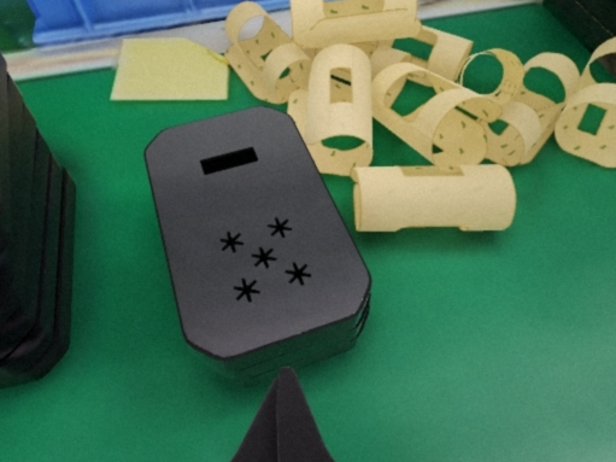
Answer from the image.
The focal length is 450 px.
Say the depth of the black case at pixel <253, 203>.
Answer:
About 236 millimeters from the camera.
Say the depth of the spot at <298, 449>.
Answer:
About 72 millimeters from the camera.
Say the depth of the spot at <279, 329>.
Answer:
About 200 millimeters from the camera.
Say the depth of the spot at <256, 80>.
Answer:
About 369 millimeters from the camera.
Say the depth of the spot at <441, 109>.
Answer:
About 256 millimeters from the camera.
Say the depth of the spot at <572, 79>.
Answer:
About 329 millimeters from the camera.
